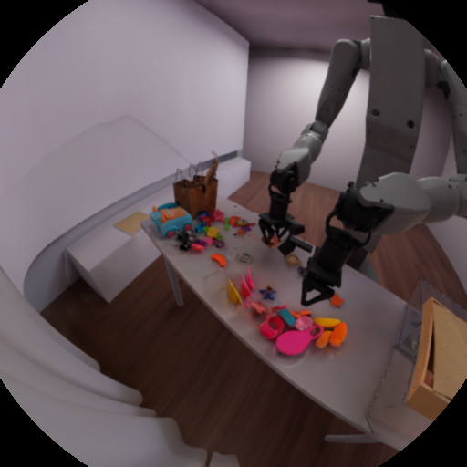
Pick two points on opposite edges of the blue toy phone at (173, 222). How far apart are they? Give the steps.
True span ≈ 17.3 cm
Edge pixels: (151, 222), (193, 222)
Span in pixels = 193 − 151 = 42 px
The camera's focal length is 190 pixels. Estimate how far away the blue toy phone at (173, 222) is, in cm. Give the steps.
Distance from the camera = focal length × true span ÷ span in pixels = 190 × 17.3 ÷ 42 = 78.3 cm
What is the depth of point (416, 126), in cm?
29.3
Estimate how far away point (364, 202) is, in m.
0.233
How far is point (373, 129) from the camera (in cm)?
42.3
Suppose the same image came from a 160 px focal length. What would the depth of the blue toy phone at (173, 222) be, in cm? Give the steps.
Distance from the camera = focal length × true span ÷ span in pixels = 160 × 17.3 ÷ 42 = 65.9 cm
